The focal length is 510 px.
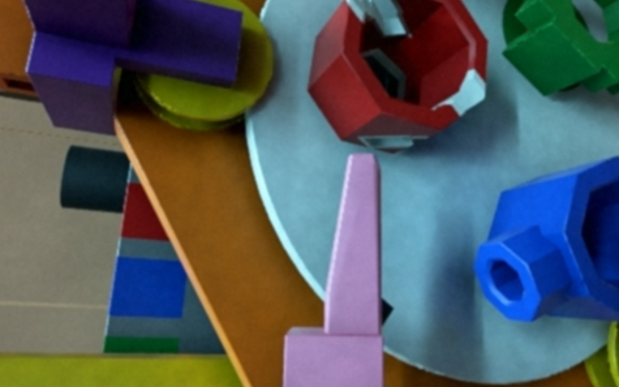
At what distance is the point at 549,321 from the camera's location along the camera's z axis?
146 mm

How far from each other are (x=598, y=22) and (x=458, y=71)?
84 millimetres

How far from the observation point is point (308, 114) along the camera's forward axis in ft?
0.434

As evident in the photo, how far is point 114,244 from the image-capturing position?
17.35 inches

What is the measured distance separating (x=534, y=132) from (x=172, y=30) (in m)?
0.110

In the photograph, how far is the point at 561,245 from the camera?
4.71 inches

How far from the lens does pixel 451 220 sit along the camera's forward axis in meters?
0.141

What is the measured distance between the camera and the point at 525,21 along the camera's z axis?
14.6 centimetres

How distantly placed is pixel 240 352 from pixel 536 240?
3.01 inches

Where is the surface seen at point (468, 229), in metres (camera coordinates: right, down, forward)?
(0.044, 0.010, 0.142)

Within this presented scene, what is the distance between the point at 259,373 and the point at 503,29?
12.5 cm

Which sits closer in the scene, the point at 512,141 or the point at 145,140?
the point at 145,140

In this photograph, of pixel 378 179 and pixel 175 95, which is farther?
pixel 175 95

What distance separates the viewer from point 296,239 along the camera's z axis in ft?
0.413

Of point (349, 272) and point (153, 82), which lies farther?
point (153, 82)

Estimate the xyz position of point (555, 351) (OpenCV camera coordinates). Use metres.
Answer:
(0.070, 0.045, 0.145)

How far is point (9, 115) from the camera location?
0.440 m
